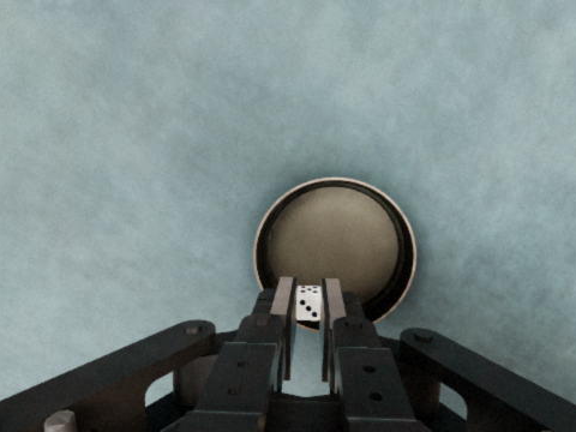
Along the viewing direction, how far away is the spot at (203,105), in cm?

about 21.2 centimetres

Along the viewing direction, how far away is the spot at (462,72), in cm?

about 20.0 centimetres

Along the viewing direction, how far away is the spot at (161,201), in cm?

about 22.3 centimetres

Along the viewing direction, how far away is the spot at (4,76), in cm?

about 21.7 centimetres

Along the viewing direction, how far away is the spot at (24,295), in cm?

about 24.0 centimetres

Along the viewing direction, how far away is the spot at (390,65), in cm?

about 20.2 centimetres

